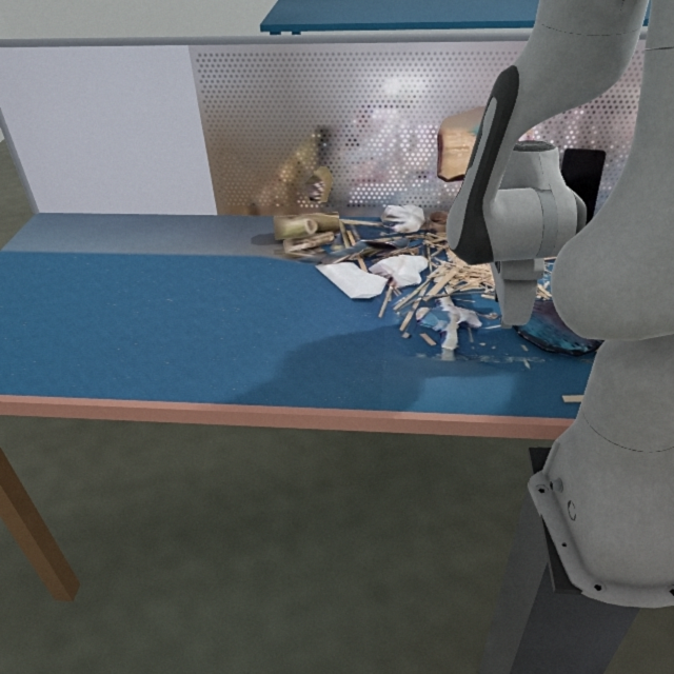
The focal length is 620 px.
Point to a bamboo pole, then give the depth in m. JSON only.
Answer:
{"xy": [303, 244], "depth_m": 1.255}

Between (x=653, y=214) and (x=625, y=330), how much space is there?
10.0cm

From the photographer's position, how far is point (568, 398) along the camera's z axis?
0.914m

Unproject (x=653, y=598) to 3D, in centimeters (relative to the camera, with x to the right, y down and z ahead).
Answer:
(34.3, 28.3, 66.8)

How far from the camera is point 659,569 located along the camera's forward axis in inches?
26.16

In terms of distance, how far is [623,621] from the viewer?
33.78 inches

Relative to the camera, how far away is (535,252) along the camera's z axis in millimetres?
823

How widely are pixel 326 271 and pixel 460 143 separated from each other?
360 millimetres

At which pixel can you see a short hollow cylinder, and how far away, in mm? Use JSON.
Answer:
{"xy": [293, 224], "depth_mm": 1269}

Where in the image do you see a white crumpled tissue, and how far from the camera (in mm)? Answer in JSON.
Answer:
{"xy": [397, 265], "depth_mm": 1170}

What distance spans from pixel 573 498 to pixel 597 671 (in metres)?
0.434

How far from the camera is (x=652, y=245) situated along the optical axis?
510mm

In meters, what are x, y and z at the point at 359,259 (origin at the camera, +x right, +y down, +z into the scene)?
(0.045, -0.154, 1.227)

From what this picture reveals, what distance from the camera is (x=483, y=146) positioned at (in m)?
0.748

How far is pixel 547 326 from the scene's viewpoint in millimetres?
1037

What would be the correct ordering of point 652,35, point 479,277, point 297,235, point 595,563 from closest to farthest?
point 652,35 < point 595,563 < point 479,277 < point 297,235

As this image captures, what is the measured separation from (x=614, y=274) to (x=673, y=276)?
1.85 inches

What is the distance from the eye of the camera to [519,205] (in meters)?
0.801

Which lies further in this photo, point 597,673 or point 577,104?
point 597,673

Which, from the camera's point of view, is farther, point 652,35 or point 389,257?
point 389,257
